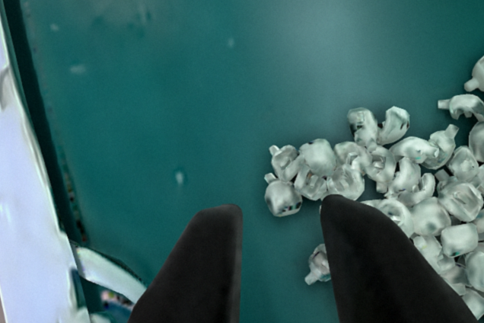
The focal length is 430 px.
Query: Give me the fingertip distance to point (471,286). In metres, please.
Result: 0.076 m
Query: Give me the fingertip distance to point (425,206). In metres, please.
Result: 0.054 m
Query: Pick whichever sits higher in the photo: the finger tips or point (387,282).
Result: the finger tips
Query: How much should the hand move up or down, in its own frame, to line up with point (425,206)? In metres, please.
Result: down by 0.017 m
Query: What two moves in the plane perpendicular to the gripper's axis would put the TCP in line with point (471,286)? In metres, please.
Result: right by 0.063 m; down by 0.041 m
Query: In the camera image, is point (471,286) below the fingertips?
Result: yes
